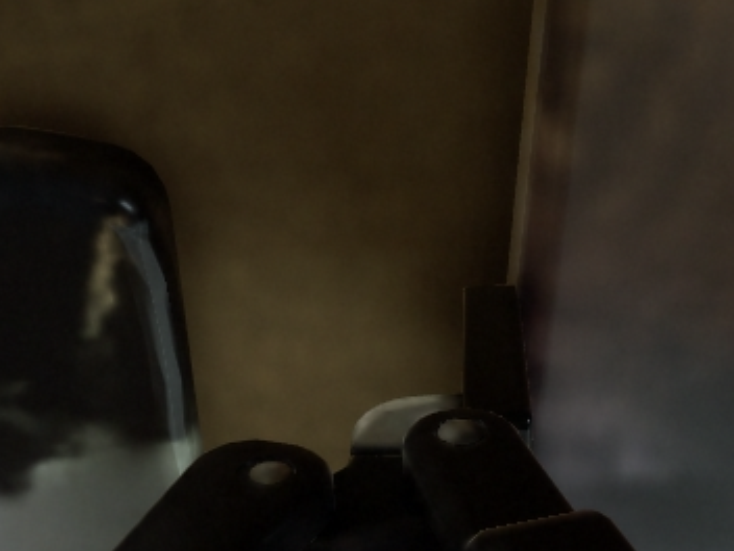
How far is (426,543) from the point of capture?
0.120m

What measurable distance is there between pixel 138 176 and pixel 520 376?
2.60 inches

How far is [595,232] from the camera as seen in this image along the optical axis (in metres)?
0.150

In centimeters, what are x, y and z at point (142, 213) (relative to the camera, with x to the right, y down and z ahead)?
(-3.0, -0.8, 17.5)

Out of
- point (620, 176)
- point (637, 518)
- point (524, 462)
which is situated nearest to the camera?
point (524, 462)

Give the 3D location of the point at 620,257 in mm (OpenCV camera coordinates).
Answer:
(30, -2, 152)

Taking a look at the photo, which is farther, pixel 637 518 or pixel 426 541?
pixel 637 518

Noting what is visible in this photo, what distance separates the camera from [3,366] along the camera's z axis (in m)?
0.186

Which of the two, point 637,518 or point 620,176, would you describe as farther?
point 637,518

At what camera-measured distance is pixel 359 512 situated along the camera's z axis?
0.398 feet

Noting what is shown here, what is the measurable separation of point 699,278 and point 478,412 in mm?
42

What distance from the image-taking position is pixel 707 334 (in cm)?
15.7

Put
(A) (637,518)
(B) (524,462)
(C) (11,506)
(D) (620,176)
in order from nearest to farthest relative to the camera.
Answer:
(B) (524,462)
(D) (620,176)
(A) (637,518)
(C) (11,506)

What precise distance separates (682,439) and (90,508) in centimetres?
9.0

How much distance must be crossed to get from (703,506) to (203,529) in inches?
3.45

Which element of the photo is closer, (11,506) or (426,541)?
(426,541)

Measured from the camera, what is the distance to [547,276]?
0.154 meters

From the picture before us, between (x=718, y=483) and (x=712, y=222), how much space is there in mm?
42

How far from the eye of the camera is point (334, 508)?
0.120 m

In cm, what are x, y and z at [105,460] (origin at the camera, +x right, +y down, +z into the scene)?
(-3.9, 2.8, 19.3)

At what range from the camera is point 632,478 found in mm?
171

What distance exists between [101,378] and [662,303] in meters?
0.082

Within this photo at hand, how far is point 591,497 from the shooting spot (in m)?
0.173
